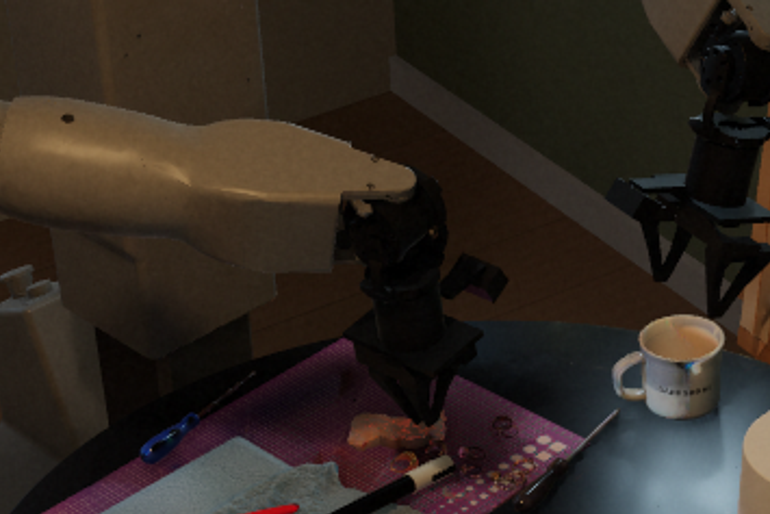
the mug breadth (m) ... 0.09
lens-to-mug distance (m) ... 2.19
